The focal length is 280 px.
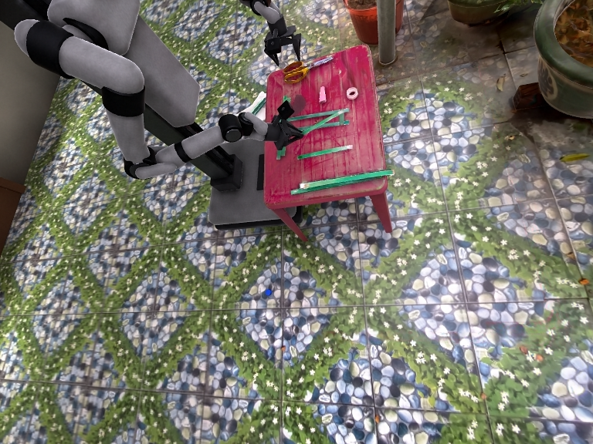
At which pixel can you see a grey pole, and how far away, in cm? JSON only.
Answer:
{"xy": [389, 37], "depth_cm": 146.4}

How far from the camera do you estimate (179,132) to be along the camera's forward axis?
3.471 ft

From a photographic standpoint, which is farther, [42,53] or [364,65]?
[364,65]

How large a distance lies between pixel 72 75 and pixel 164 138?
0.461m

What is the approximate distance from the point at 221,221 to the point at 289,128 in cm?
69.4

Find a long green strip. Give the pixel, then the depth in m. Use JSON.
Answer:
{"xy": [370, 176], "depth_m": 0.901}

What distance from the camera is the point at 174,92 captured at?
33.84 inches

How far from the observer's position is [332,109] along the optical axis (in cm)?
104.5

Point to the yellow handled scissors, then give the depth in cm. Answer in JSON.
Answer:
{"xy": [312, 65], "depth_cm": 113.0}

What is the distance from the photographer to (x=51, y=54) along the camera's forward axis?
584mm

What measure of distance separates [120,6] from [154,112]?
1.056 ft

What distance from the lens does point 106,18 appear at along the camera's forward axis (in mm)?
632

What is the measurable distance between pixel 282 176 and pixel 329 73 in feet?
1.495

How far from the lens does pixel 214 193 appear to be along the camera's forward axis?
4.839 ft

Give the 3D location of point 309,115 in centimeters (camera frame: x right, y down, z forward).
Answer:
(4.8, -40.0, 106.6)

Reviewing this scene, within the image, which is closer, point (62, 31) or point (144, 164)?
point (62, 31)

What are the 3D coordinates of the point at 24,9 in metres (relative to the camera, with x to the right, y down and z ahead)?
(-0.604, -0.472, 0.632)

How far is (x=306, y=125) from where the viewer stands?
1061 mm

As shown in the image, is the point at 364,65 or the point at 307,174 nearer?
the point at 307,174

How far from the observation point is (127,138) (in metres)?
0.725
